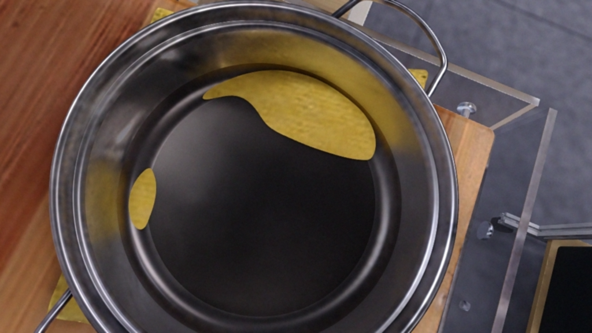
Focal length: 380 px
Operator: The silver metal pot @ (378, 240) — depth? Measure in m. Answer in JSON.
Robot: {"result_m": 0.121}
Operator: Any idea how far the spot at (571, 18) is from the silver metal pot @ (378, 240)? Measure in m. Answer in JSON.
Robot: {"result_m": 1.039}
Operator: Between the spot at (553, 304) and the spot at (188, 3), how far is it? Measure in m. Answer in JSON.
Robot: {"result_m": 0.733}
Operator: For the spot at (145, 74) and the spot at (543, 4), whose distance to the camera is larger? Answer in JSON.
Robot: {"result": "spot at (543, 4)"}
Operator: Which is closer: the spot at (553, 304), the spot at (519, 68)? Answer in JSON.
Robot: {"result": "spot at (553, 304)"}
Operator: The spot at (225, 319) is it farther from camera than the spot at (188, 3)? Answer in JSON.
Robot: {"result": false}
